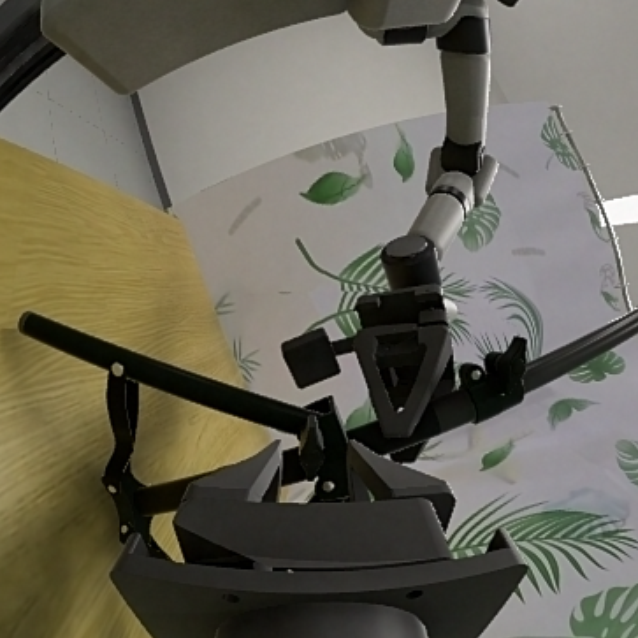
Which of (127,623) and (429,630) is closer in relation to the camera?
(429,630)

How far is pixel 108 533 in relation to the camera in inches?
7.07

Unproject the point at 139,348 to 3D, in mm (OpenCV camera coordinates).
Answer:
(-198, 30, 337)

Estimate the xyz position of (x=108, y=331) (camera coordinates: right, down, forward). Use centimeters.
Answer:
(-20.8, 0.8, 28.9)

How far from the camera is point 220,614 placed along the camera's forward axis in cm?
5.4

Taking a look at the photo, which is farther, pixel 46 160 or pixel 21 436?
pixel 46 160

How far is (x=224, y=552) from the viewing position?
66mm

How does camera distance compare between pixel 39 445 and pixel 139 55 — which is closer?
pixel 39 445

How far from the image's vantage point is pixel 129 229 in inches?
15.67

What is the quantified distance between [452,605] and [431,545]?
0.019 metres

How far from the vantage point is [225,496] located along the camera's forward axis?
7.9cm

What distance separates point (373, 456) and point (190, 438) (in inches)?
12.47

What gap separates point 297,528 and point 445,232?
391 millimetres

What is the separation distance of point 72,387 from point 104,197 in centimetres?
26.3

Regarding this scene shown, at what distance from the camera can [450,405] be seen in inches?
7.14

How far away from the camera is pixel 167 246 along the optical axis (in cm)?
51.4

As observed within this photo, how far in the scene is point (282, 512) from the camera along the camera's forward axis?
0.248ft
